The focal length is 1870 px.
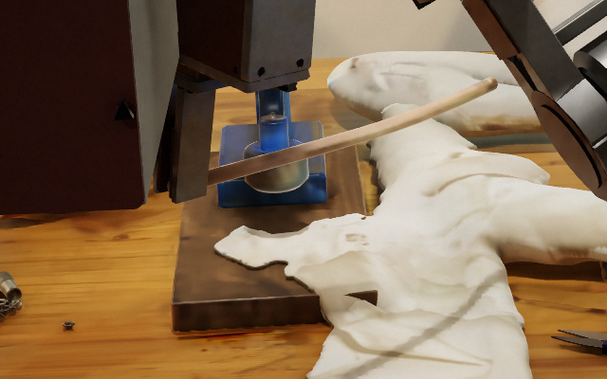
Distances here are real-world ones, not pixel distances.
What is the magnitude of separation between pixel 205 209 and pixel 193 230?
0.132ft

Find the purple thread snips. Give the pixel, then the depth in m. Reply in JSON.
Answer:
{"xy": [589, 340], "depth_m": 1.197}

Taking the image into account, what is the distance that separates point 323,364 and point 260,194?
238mm

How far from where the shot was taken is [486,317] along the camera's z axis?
1.221m

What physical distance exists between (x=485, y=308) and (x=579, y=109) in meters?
0.319

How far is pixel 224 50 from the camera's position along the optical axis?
951 mm

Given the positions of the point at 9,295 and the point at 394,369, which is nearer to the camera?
the point at 394,369

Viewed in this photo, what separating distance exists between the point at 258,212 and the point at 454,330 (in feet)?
0.739

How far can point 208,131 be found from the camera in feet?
3.361

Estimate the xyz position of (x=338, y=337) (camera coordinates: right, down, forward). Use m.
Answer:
(0.023, 0.097, 1.222)

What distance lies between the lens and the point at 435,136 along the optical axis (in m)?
1.479

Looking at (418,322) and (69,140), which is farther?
(418,322)

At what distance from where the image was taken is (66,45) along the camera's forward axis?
0.573 metres

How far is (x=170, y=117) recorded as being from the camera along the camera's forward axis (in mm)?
1027

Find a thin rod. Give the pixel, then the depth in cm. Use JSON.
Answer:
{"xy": [260, 166], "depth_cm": 107.4}

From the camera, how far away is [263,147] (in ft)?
4.322

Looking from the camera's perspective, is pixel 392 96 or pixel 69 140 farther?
pixel 392 96

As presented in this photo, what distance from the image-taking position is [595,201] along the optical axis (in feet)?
4.314

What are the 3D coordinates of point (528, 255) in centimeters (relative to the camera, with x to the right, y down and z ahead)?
(15.7, 4.6, 130.2)
